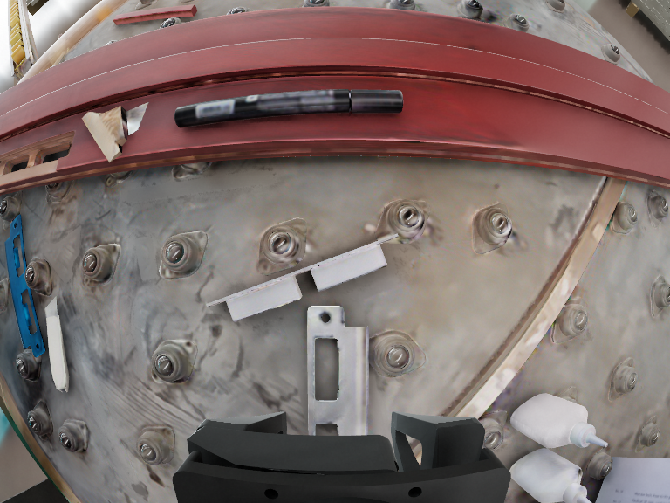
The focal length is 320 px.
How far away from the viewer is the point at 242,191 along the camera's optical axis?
222 millimetres

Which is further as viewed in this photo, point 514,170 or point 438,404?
point 514,170

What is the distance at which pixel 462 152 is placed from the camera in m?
0.199

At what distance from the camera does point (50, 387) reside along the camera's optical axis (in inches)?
7.60

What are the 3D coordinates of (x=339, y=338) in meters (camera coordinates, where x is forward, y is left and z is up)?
(0.202, -0.003, -0.056)

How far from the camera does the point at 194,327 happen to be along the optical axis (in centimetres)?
20.6

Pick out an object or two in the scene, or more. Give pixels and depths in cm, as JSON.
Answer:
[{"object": "blue strike plate", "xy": [33, 340], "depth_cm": 19.6}, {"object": "silver strike plate", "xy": [352, 379], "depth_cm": 19.7}, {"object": "whitish metal strip", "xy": [236, 305], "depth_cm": 19.3}, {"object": "black marker cap", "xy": [377, 103], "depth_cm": 17.7}, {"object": "white glue bottle", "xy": [568, 428], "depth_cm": 14.0}, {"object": "black marker pen", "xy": [265, 102], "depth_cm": 17.4}]

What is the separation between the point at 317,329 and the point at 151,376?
13.2 cm

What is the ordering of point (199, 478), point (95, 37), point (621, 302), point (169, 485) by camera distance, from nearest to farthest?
point (199, 478) → point (169, 485) → point (621, 302) → point (95, 37)

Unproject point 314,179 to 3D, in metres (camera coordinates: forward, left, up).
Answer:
(0.224, 0.015, 0.051)

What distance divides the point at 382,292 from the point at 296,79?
15.4cm

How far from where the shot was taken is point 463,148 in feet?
0.635

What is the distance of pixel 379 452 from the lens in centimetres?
8.6

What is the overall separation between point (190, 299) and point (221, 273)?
0.096 ft

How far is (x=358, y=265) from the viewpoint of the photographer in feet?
0.650

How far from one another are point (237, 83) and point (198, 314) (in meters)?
0.162

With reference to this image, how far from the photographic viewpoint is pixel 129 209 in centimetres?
22.0

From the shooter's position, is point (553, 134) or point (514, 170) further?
point (514, 170)
